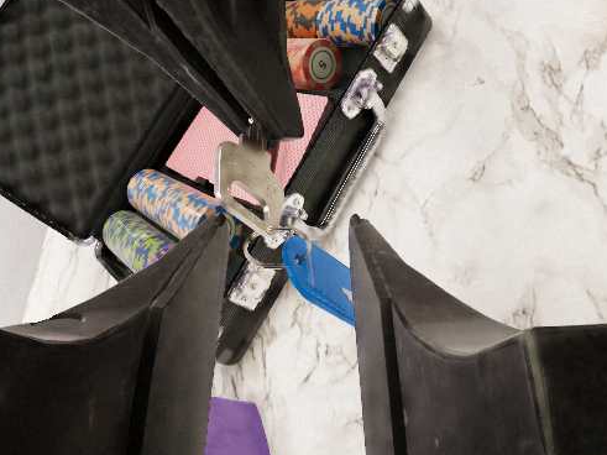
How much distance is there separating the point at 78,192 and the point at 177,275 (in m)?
0.407

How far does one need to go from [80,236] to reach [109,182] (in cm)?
5.8

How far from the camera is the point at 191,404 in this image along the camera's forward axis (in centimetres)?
10.6

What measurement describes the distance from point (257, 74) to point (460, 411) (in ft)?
0.378

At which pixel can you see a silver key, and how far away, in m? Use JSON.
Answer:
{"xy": [244, 166], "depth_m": 0.137}

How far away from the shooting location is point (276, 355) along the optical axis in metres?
0.320

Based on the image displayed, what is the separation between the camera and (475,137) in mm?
298

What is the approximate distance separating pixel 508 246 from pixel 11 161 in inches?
16.87

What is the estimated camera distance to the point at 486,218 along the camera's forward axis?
0.271m

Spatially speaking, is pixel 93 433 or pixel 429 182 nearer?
pixel 93 433

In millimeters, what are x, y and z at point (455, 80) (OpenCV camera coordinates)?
(100, -96, 328)

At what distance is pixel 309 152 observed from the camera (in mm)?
326

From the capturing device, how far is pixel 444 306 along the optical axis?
0.279 feet

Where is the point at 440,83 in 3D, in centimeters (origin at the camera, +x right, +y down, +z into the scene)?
(9.2, -9.6, 33.5)

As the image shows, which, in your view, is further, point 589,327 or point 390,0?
point 390,0

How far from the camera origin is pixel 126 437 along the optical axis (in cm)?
7.3

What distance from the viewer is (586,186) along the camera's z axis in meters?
0.240

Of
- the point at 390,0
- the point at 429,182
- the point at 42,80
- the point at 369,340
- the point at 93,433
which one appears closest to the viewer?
the point at 93,433
